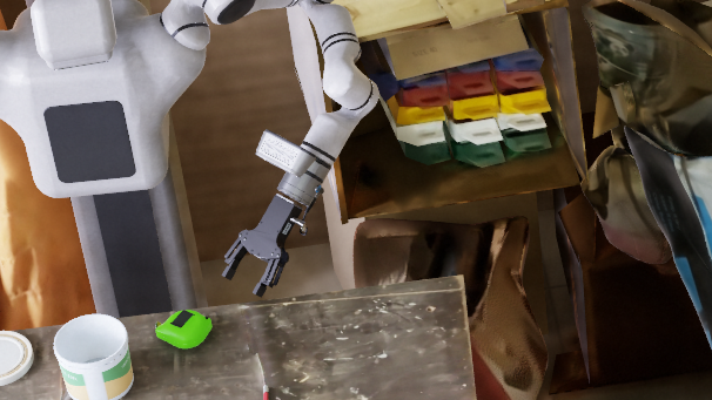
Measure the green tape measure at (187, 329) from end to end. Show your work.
Actual span ≈ 6.6 cm
Edge pixels: (166, 319), (205, 338)
Span in the image = √((205 − 166)² + (338 − 319)²) = 43 px
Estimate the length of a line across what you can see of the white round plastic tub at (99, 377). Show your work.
Actual span ≈ 10.5 cm
Edge pixels: (60, 364), (130, 355)
Span in the image = √((130 − 60)² + (364 − 355)²) = 71 px
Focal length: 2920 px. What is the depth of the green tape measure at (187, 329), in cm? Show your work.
Distance = focal length × actual span / span in the image = 2920 × 6.6 / 43 = 448.2 cm
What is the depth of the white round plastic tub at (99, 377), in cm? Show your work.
Distance = focal length × actual span / span in the image = 2920 × 10.5 / 71 = 431.8 cm
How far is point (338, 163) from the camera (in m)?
5.102
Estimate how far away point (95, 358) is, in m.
4.422
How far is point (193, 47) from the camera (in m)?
4.343
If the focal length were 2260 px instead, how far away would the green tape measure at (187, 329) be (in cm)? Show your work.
Distance = focal length × actual span / span in the image = 2260 × 6.6 / 43 = 346.9 cm
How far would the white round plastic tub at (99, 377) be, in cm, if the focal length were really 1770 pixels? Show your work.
Distance = focal length × actual span / span in the image = 1770 × 10.5 / 71 = 261.8 cm
